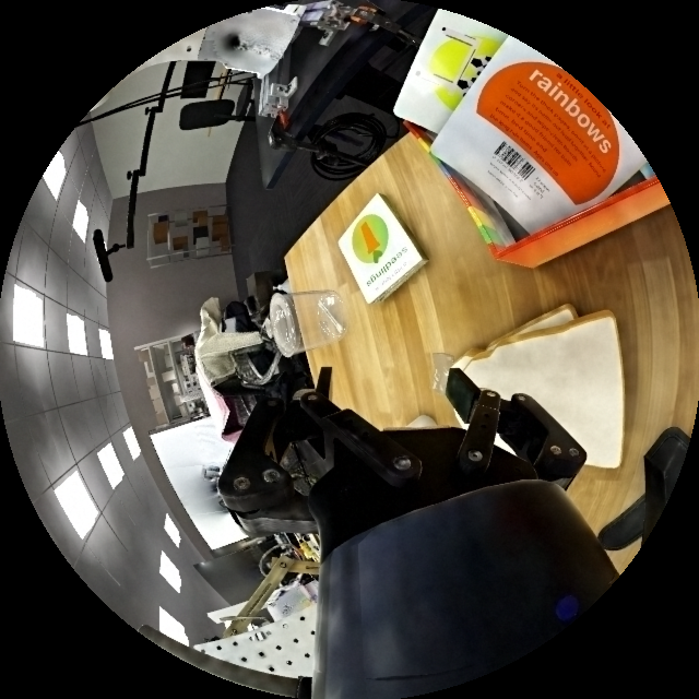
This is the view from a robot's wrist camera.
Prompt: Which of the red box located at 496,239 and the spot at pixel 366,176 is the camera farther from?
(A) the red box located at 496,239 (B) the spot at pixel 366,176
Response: B

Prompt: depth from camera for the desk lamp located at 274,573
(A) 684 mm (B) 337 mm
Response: B

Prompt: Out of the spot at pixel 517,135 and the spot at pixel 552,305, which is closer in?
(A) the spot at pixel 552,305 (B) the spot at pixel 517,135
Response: B

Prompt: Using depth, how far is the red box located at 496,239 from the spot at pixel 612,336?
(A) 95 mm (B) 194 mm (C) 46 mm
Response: A

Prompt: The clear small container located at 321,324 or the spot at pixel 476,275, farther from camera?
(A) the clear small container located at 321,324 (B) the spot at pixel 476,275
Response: A

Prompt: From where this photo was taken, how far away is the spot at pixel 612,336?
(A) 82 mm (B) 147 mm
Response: A

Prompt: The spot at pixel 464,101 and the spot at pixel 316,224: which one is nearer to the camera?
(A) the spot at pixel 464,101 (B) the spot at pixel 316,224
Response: A

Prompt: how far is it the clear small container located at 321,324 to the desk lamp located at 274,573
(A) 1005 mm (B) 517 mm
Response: B

